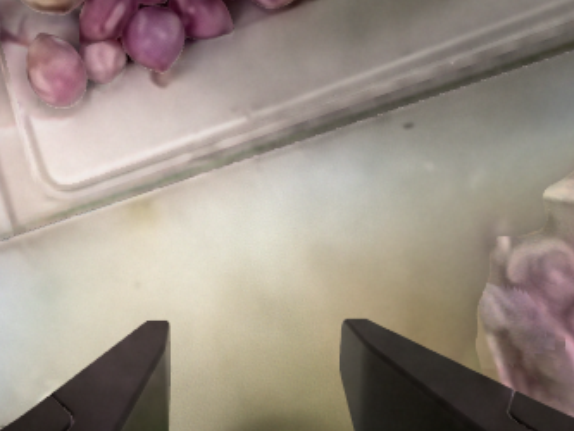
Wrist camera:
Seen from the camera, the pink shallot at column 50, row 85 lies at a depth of 0.244 m.
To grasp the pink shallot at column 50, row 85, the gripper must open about 0.023 m.
